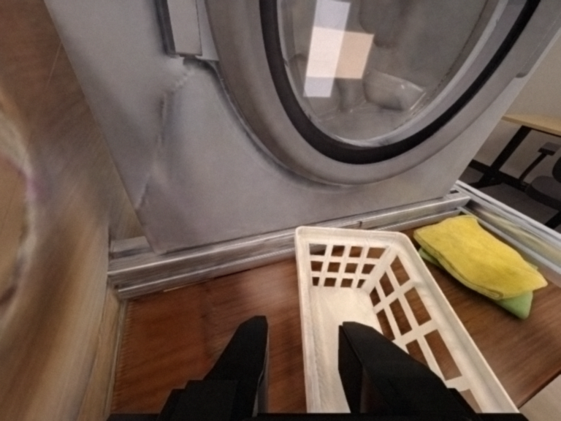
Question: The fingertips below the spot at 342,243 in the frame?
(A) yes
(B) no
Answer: A

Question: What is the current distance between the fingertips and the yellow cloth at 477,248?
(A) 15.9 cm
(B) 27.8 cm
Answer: B

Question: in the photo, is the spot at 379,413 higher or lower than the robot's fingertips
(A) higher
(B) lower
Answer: B

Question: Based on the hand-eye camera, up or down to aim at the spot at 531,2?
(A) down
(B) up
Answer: B

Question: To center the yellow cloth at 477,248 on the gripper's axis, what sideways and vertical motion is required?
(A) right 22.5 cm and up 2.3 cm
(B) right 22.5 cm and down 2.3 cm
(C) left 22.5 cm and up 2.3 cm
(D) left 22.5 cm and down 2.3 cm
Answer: B

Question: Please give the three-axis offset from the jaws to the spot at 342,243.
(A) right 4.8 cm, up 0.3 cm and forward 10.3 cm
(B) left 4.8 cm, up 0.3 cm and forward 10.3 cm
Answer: A

